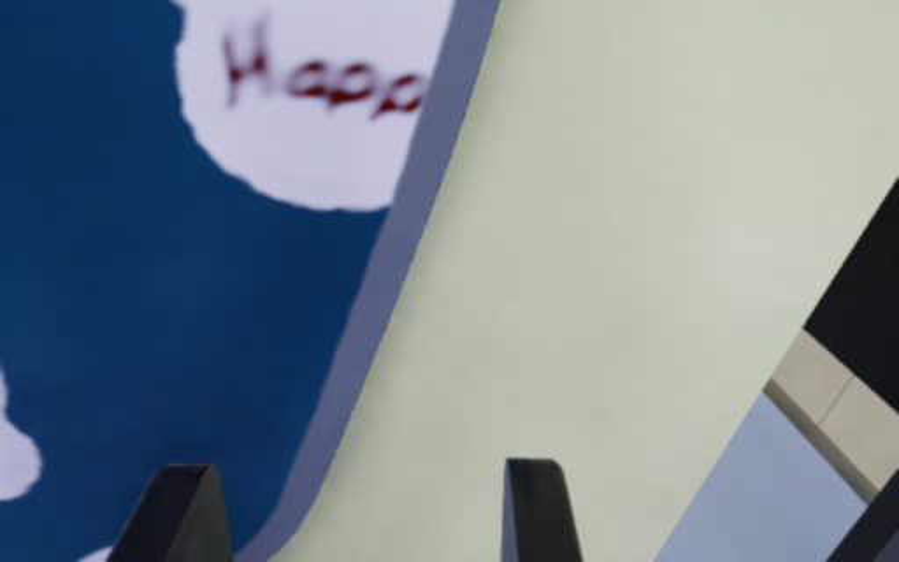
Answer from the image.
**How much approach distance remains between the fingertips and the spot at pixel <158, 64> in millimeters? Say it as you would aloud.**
Fifty-seven millimetres

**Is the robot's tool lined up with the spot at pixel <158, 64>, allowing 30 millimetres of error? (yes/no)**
No

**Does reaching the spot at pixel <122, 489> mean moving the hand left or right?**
Left

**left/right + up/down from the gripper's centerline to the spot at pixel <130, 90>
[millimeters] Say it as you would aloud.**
Left forty-four millimetres, up forty-three millimetres

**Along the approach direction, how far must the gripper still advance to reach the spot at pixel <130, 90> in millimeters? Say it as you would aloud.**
Fifty-six millimetres

